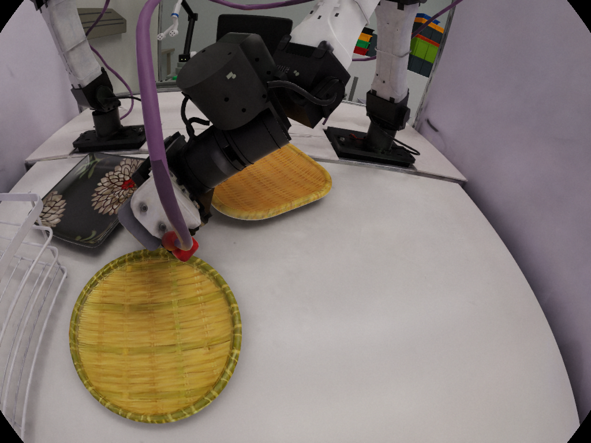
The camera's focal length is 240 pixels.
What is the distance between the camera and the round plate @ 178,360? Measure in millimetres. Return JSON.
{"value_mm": 171}
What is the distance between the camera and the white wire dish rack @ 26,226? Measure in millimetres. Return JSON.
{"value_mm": 113}
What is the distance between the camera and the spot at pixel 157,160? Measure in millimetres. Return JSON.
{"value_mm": 74}
